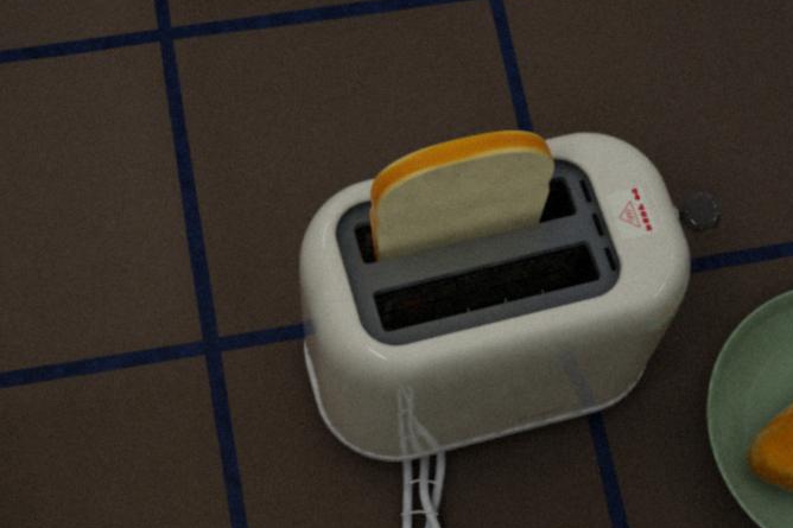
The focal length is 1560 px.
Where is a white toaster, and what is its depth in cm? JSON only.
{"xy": [603, 319], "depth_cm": 89.0}
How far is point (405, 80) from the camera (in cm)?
112.4
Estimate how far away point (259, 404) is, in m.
1.03
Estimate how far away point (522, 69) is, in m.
1.14
